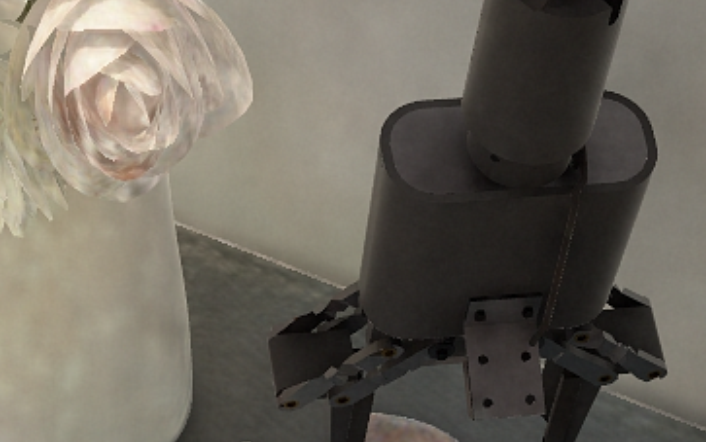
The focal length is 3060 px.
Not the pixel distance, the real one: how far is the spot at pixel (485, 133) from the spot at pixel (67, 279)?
19.6 centimetres
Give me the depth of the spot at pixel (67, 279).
115.1 centimetres
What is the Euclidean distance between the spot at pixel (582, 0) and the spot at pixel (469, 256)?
13.9 centimetres
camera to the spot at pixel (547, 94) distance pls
101.1 centimetres
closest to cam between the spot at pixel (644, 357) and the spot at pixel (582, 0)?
the spot at pixel (582, 0)
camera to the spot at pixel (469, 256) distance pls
108.9 centimetres
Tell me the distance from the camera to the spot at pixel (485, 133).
104.0 centimetres
